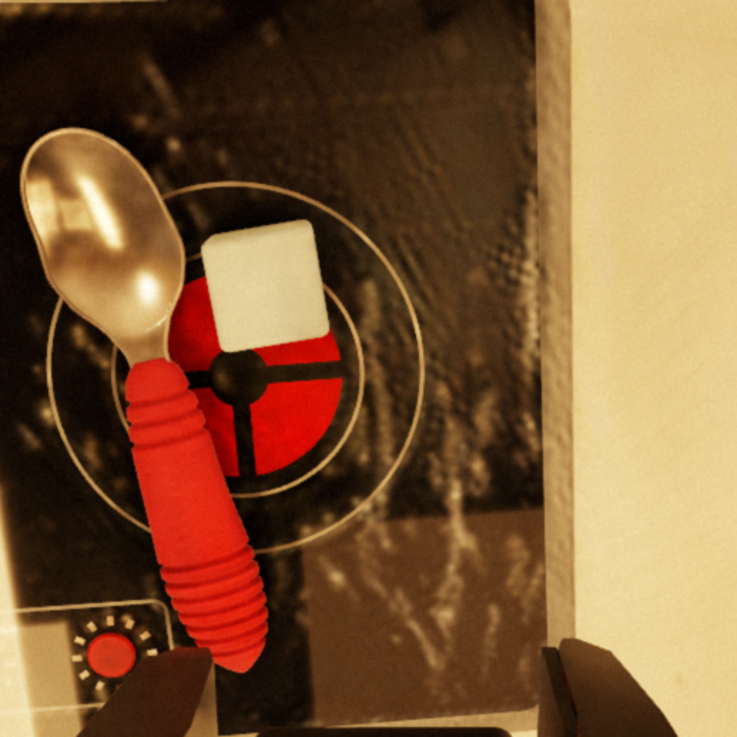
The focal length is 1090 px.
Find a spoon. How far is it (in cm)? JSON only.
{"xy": [87, 254], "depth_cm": 25.4}
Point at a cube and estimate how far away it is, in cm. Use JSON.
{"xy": [254, 263], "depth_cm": 23.3}
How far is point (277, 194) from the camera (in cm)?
25.4
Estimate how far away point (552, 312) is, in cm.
26.4
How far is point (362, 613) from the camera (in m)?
0.283
